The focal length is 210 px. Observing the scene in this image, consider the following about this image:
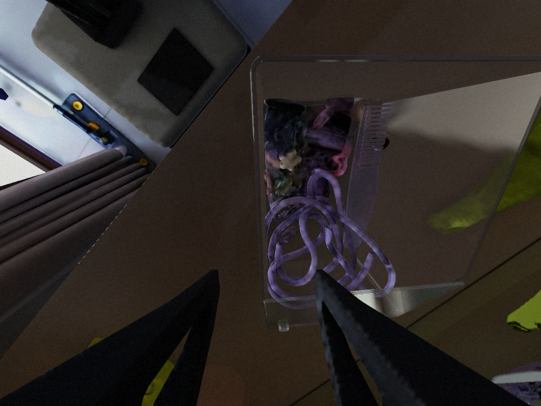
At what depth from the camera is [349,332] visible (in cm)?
6.5

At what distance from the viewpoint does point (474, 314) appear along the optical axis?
0.28 meters

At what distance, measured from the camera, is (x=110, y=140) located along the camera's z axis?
882mm

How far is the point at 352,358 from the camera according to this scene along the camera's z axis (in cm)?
8.2

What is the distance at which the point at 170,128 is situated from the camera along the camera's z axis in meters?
0.75

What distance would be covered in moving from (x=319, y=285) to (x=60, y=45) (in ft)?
3.19

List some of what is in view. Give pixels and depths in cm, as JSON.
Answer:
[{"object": "flat mop", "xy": [88, 122], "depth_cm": 86.4}, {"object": "cream flower hair clip", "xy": [290, 158], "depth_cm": 17.5}, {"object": "lilac hair clip", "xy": [326, 139], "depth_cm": 18.2}, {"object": "purple coiled cord", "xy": [329, 214], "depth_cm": 18.4}, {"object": "translucent purple comb", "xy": [365, 197], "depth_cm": 20.0}]

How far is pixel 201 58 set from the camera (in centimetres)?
67.0

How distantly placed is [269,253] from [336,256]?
6.1cm

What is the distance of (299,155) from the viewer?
0.18 metres

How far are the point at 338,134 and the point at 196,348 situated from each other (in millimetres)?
178

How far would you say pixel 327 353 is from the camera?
0.290 feet

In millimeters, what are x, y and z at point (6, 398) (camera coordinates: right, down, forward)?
(-46, 34, 37)

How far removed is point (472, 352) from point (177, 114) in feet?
2.86

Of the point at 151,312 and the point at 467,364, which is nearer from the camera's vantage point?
the point at 151,312

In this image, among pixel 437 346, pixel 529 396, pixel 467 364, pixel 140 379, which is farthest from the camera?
pixel 437 346

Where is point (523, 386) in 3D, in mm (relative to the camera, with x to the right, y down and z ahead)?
(257, 186, 217)

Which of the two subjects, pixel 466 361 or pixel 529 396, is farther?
pixel 466 361
